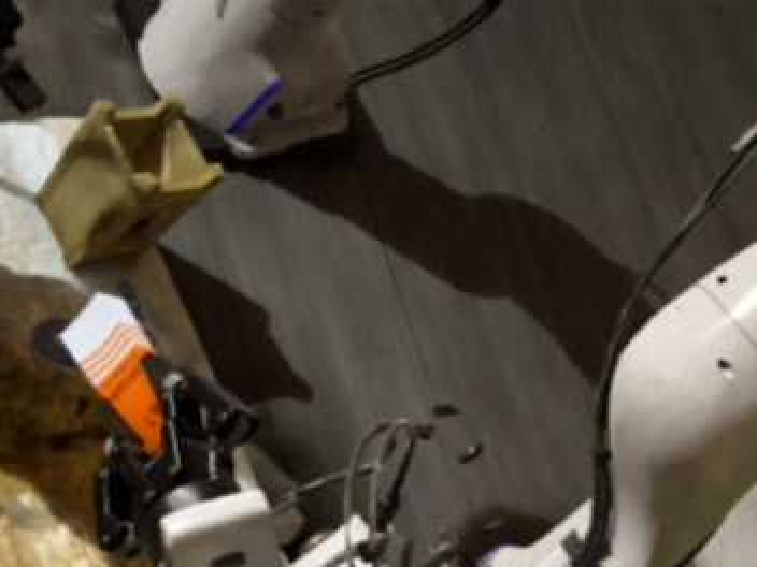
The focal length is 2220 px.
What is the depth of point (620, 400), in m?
1.27
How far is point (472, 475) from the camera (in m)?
2.01
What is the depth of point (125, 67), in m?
2.00
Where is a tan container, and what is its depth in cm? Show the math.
Pixel: (160, 177)
Opposite edges: (55, 235), (180, 120)
Size in the image = sqrt((180 - 55)^2 + (235 - 120)^2) = 170 px
True size ≈ 14.0 cm
Distance from the camera = focal length * true size / size in the image = 2220 * 14.0 / 170 = 182.8 cm
